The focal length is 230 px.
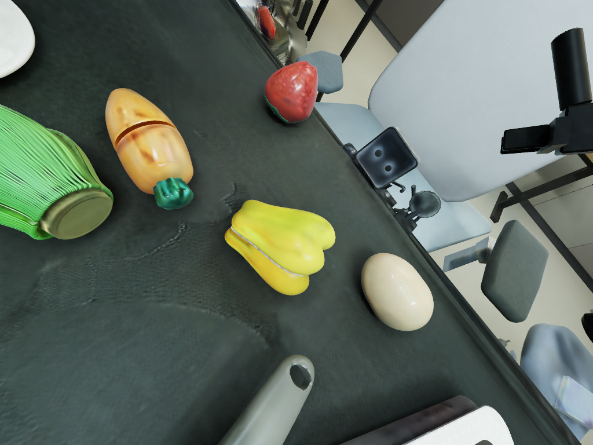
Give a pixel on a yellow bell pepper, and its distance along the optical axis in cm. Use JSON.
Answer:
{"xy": [303, 248], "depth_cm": 11.9}

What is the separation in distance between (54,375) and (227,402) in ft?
0.249

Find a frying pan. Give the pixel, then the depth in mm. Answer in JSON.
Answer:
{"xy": [285, 398], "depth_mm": 99}

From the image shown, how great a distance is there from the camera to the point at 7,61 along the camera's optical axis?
4.98 inches

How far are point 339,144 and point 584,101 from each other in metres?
0.266

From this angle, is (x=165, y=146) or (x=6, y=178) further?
(x=165, y=146)

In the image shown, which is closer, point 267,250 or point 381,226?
point 267,250

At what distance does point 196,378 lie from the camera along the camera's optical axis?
0.118 metres

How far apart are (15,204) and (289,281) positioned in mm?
114

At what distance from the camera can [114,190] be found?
13.6cm

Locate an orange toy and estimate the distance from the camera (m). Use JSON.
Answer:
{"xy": [162, 151], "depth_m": 0.122}

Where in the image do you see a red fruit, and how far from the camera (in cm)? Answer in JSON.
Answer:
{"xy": [299, 92], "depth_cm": 19.1}

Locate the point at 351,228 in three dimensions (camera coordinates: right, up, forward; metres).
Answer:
(0.050, -0.005, 0.211)

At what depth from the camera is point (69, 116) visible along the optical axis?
0.461 ft

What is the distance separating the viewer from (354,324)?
0.566 ft

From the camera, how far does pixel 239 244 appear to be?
13.4cm

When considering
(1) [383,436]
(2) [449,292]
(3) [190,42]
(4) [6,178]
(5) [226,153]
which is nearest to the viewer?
(4) [6,178]

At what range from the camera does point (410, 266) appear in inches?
6.45

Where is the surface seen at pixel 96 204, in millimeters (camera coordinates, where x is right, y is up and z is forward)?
(-91, 8, 106)

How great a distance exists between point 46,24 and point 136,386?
0.773 feet

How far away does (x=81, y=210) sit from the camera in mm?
100
